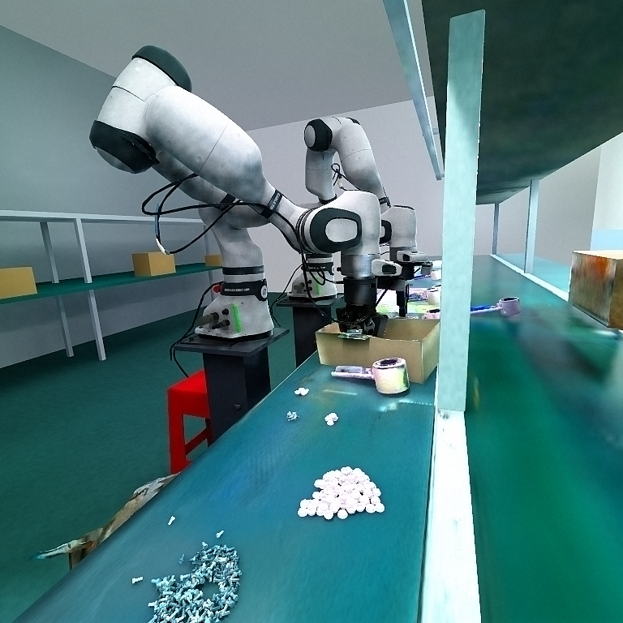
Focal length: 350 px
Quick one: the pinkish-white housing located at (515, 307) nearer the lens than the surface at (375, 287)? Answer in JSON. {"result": false}
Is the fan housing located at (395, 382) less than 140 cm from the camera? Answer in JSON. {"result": true}
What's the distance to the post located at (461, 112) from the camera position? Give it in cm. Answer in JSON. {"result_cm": 47.5}
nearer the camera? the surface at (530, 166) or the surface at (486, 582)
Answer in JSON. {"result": "surface at (486, 582)"}
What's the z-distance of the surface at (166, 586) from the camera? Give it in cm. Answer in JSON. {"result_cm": 29.4}
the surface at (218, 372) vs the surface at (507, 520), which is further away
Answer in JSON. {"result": "surface at (218, 372)"}
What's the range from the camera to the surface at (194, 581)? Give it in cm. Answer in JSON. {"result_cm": 29.1}
